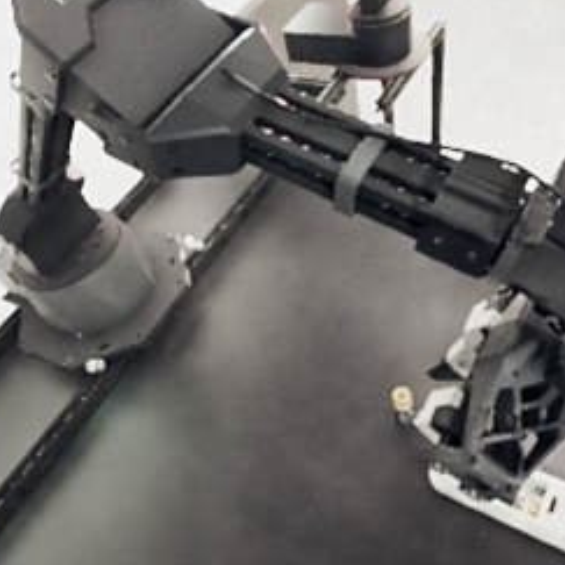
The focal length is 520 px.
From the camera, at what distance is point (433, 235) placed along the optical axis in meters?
0.24

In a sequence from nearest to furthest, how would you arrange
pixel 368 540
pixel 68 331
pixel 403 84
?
pixel 368 540 → pixel 68 331 → pixel 403 84

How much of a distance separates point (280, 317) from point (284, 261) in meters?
0.08

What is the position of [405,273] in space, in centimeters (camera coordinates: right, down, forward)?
(13.8, -0.7, 57.7)

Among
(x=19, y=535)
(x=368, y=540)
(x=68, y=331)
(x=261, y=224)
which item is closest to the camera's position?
(x=368, y=540)

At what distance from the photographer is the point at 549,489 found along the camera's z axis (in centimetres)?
38.0

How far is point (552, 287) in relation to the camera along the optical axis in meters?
0.23

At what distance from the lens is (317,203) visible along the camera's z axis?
68.5 centimetres

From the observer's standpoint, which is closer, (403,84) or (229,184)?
(229,184)

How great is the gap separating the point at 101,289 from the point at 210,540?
0.897ft

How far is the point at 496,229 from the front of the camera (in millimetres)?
224

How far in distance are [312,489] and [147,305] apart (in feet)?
0.91

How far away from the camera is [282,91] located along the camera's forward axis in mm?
276

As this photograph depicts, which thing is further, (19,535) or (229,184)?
(229,184)

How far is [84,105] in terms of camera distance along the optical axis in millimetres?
270

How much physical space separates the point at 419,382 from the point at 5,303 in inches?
20.17

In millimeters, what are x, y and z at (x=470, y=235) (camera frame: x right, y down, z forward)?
(82, -19, 225)

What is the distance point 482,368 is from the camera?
0.29 m

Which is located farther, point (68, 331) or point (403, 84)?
point (403, 84)

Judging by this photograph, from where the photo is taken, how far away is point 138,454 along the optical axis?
1.647ft

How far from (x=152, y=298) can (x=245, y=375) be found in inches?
5.64

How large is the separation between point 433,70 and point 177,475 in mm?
813

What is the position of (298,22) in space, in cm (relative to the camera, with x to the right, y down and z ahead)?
(3.0, -41.0, 89.1)
